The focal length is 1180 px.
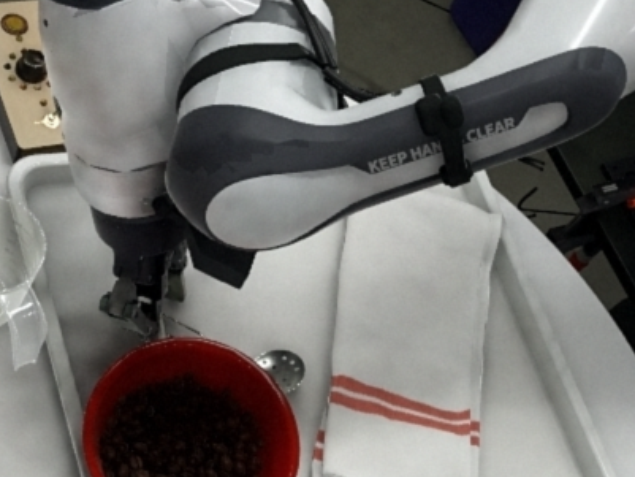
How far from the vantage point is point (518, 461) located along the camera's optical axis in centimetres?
101.2

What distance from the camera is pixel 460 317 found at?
3.435 ft

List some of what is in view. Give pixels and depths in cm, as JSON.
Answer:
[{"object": "clear measuring cup", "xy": [5, 254], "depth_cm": 92.7}, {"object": "white towel", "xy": [429, 366], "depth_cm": 101.4}, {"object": "metal slotted spoon", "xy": [265, 366], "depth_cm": 96.9}]

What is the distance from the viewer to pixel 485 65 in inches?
25.22

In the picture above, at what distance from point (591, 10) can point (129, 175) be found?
30.4 cm

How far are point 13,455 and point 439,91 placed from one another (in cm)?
44.1

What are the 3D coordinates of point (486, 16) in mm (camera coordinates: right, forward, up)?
(323, 2269, 421)

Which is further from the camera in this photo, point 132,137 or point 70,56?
point 132,137

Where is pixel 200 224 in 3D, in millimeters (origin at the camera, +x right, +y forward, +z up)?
(-66, 670, 8)

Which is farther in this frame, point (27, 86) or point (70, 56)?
point (27, 86)

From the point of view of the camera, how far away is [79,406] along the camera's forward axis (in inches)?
34.41

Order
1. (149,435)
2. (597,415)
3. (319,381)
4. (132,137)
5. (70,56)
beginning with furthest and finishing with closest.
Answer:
(597,415) → (319,381) → (149,435) → (132,137) → (70,56)

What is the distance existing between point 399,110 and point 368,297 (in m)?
0.406

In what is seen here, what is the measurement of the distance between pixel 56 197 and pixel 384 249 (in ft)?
0.954

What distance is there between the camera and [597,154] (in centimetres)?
123.3

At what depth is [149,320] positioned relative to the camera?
2.914 ft

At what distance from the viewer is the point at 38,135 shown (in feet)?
3.225

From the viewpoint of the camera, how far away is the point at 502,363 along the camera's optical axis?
3.478 feet
